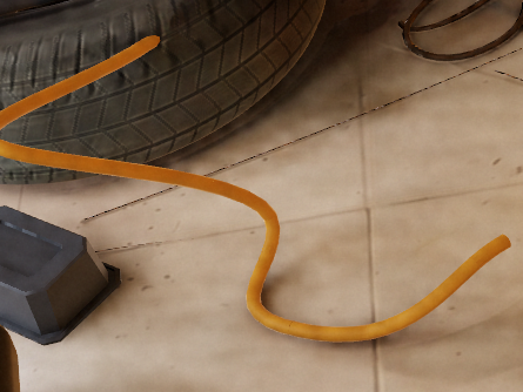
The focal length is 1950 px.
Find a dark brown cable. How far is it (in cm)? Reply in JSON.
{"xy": [471, 8], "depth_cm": 224.8}
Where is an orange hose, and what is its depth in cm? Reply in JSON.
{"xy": [85, 76], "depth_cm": 200.9}
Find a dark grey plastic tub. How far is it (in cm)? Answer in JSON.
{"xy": [37, 294], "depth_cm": 200.7}
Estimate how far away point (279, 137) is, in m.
2.177
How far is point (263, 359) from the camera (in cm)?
191.4
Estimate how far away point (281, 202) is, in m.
2.090
